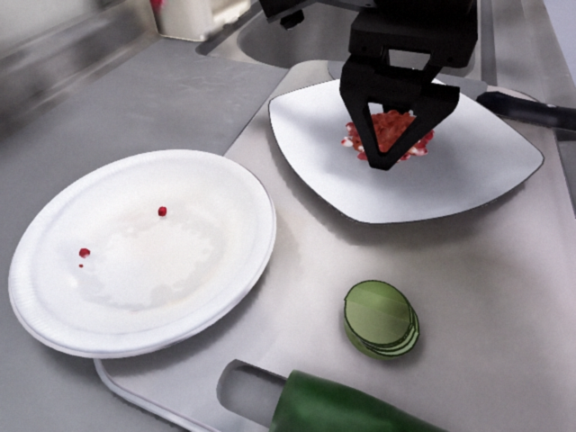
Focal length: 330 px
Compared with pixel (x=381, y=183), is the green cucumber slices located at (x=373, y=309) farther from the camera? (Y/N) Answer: N.
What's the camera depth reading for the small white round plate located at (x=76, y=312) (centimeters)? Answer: 17.2 centimeters.
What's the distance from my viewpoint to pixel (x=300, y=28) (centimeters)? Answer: 70.9 centimeters.
